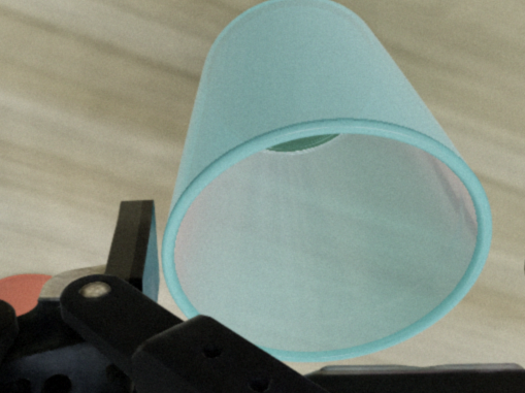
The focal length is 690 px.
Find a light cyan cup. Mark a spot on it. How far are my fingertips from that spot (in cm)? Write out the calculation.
Where the fingertips would meet: pixel (332, 212), depth ≈ 17.1 cm
Light cyan cup: pixel (339, 190), depth ≈ 21.9 cm
Forward = object depth - fingertip depth = 21.9 - 17.1 = 4.8 cm
Right of the fingertips ≈ 1.1 cm
Down from the fingertips ≈ -1.0 cm
Distance = sqrt(forward^2 + right^2 + down^2) = sqrt(4.8^2 + 1.1^2 + (-1.0)^2) = 5.0 cm
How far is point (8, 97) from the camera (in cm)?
22.5
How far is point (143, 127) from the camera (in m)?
0.23
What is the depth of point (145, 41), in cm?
21.2
